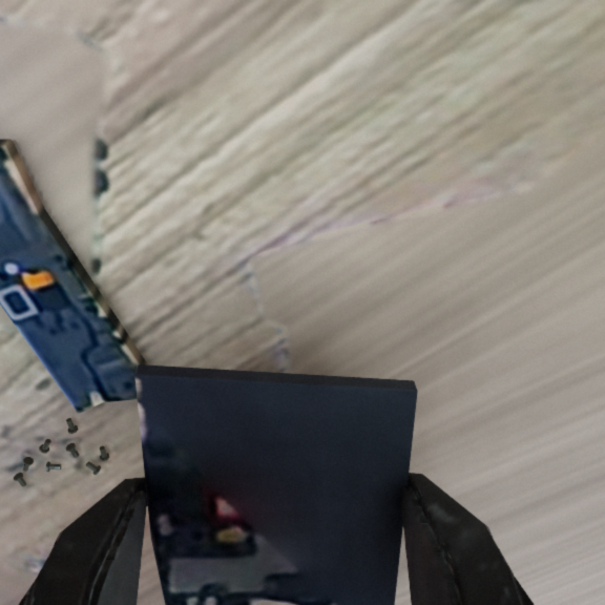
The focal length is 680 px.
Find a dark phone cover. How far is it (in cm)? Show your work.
Location: (334, 445)
Edge pixels: (146, 484), (402, 499)
Size in pixels = sqrt((402 - 146)**2 + (499 - 484)**2) = 256 px
Real size ~ 4.3 cm
Distance = focal length * real size / size in pixels = 680 * 4.3 / 256 = 11.4 cm
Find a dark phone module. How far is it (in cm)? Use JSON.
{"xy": [99, 352], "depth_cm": 15.2}
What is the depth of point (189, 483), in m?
0.113
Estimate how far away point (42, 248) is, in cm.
13.8
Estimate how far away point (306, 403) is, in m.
0.104
